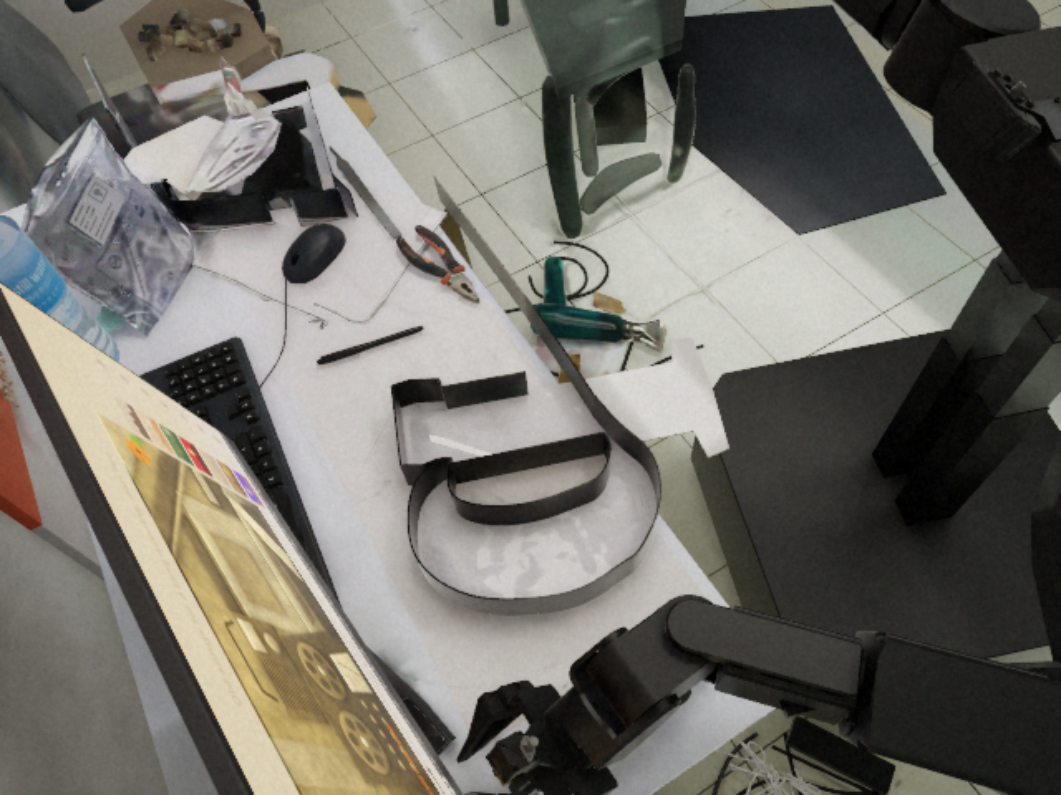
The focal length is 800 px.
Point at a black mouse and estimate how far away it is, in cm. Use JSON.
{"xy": [317, 242], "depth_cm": 110.0}
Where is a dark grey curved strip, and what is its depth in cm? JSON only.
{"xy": [499, 494], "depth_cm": 90.4}
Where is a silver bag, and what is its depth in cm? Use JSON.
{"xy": [113, 259], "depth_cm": 105.6}
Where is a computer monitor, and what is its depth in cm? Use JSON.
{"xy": [249, 726], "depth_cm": 42.3}
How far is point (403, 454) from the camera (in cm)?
91.7
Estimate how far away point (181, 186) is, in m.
1.151
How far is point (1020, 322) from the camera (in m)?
1.060
